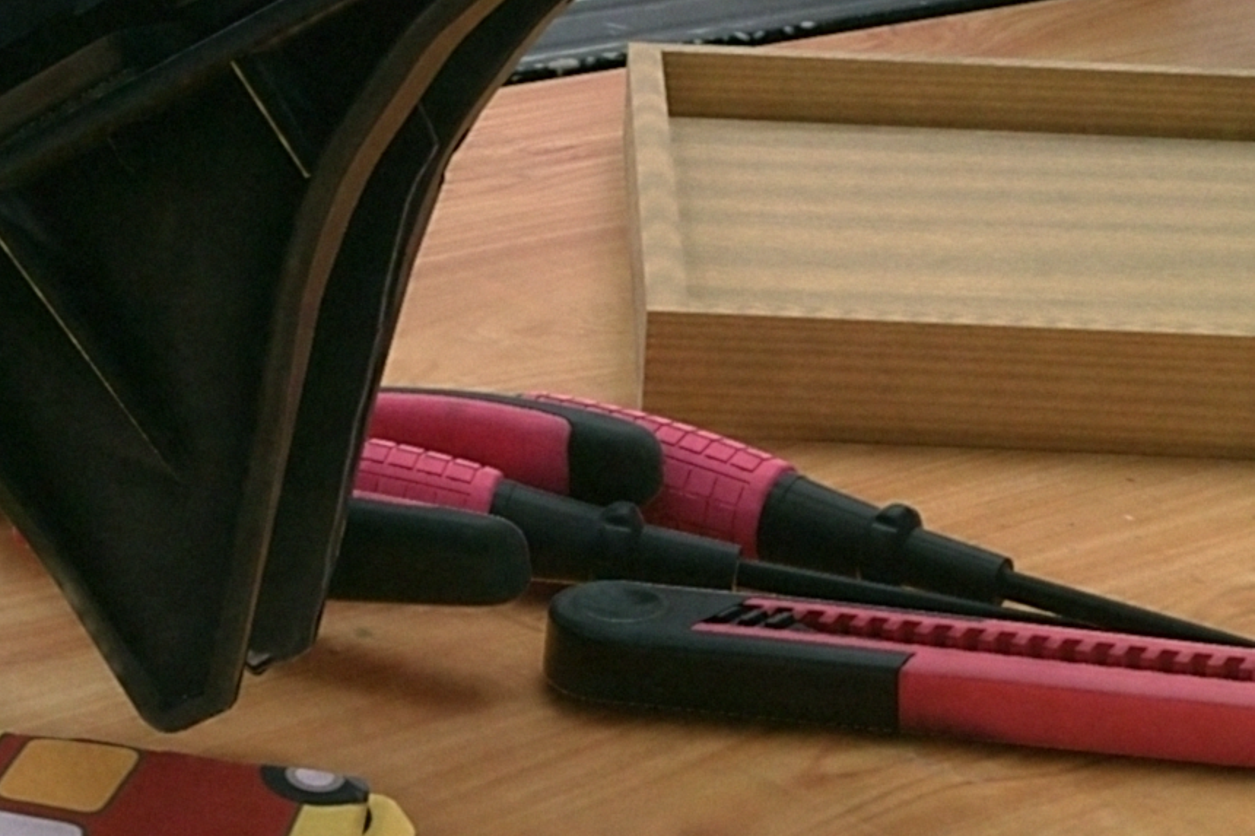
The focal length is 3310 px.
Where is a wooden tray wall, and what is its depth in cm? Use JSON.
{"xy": [981, 382], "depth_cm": 63.2}
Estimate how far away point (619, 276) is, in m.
0.73
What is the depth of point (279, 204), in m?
0.43
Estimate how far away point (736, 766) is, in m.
0.50
